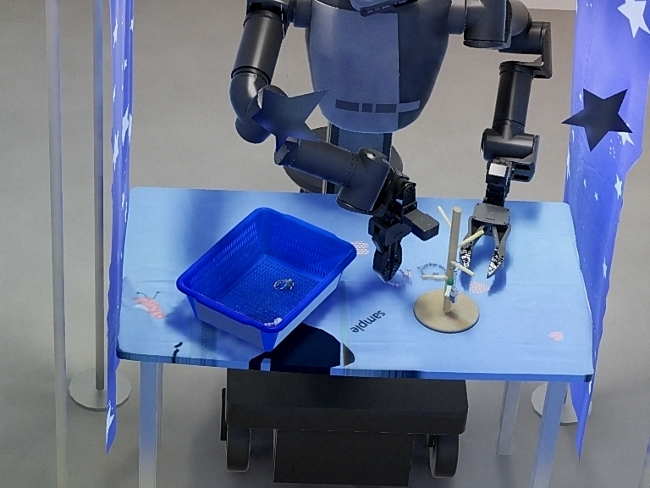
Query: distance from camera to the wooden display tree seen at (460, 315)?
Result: 429 centimeters
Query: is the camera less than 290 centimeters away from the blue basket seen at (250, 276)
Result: no
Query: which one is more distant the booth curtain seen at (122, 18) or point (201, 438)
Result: point (201, 438)
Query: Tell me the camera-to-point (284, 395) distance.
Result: 474 centimeters
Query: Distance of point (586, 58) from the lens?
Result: 410 centimeters
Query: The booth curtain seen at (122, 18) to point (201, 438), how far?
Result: 150 centimeters
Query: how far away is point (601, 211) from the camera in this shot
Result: 413 centimeters
